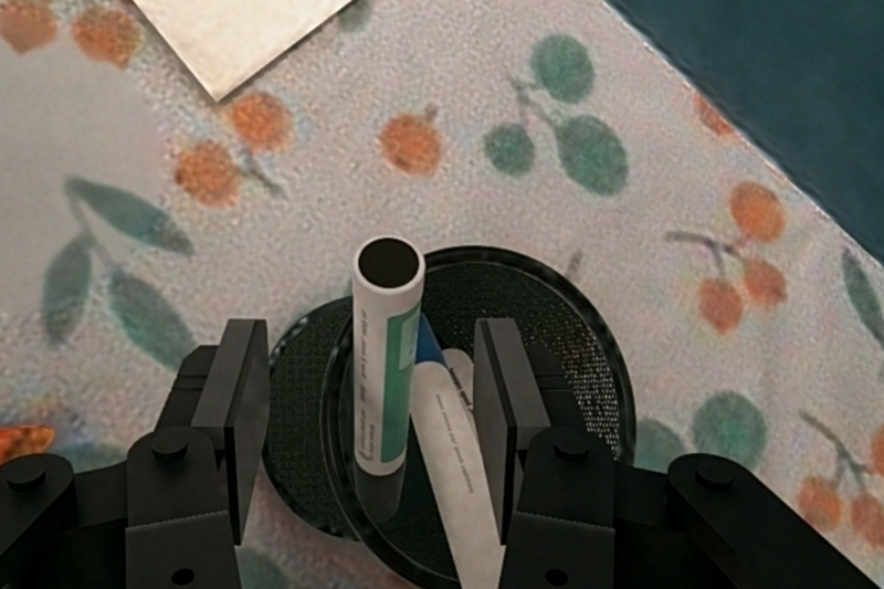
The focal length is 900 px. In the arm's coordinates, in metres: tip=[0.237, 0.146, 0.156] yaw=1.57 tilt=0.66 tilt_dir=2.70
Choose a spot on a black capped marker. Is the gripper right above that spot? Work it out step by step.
Black capped marker: at (381, 375)
Spot straight below the gripper: (230, 391)
Offset right in the image: about 0.019 m
Offset up in the image: about 0.002 m
Image right, in the arm's axes = (cos(yaw), sin(yaw)) = (cos(1.57), sin(1.57)) = (0.001, 1.000)
Image up, in the arm's axes = (-sin(yaw), cos(yaw)) = (-1.000, 0.001)
Move = offset right * image right + offset up * image up = 0.019 * (0.001, 1.000) + 0.002 * (-1.000, 0.001) = (-0.002, 0.019) m
New position = tip + move = (0.237, 0.146) + (-0.002, 0.019) = (0.235, 0.165) m
Length of the move = sqrt((-0.002)^2 + 0.019^2) = 0.019 m
Lined up (within 0.02 m)? 0.019 < 0.02, so yes
